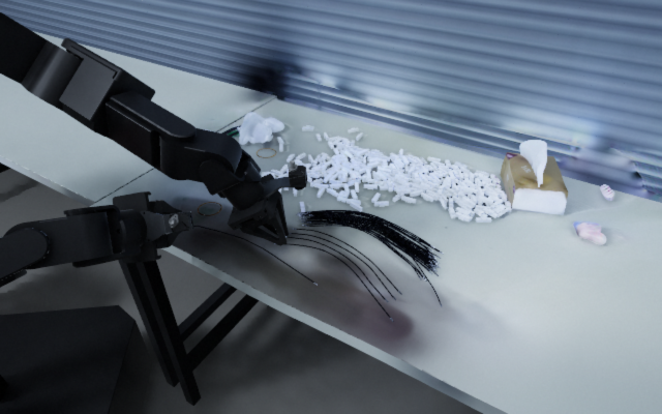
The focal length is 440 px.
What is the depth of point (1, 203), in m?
2.07
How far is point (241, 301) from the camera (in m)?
1.38
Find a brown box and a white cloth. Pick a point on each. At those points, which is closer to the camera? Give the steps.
Brown box: pixel (535, 184), depth ≈ 82.3 cm
White cloth: pixel (261, 130), depth ≈ 103.3 cm
Depths: 82.3 < 103.3
Answer: brown box
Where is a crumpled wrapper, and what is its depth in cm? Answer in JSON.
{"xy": [582, 231], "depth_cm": 77.8}
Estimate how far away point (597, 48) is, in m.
0.86
